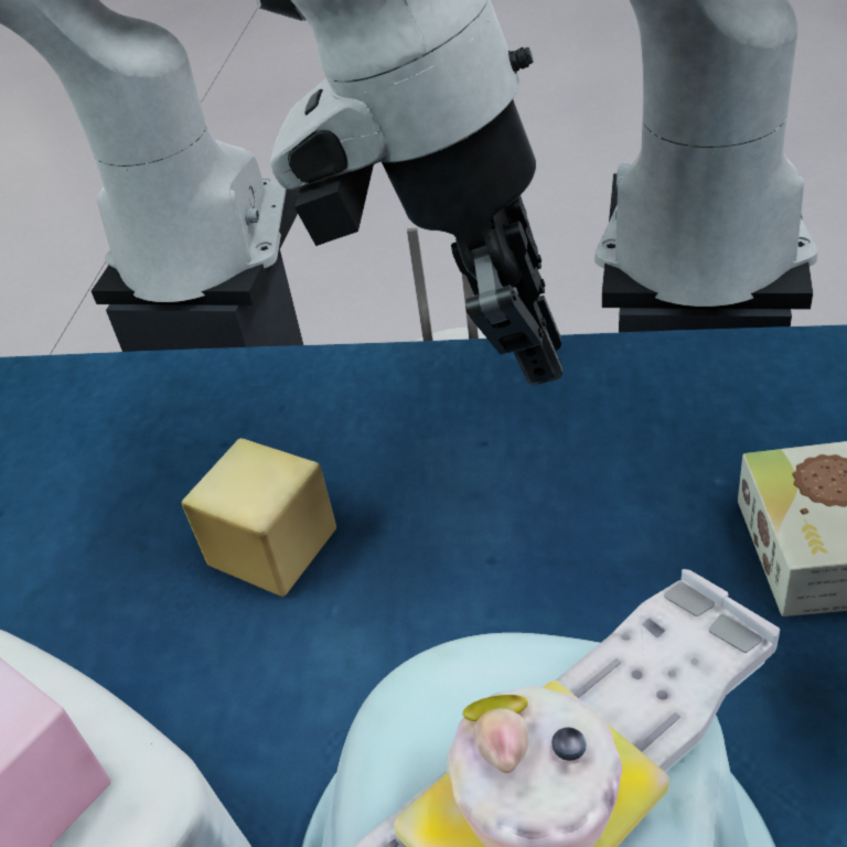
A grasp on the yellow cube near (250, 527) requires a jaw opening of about 9.8 cm.
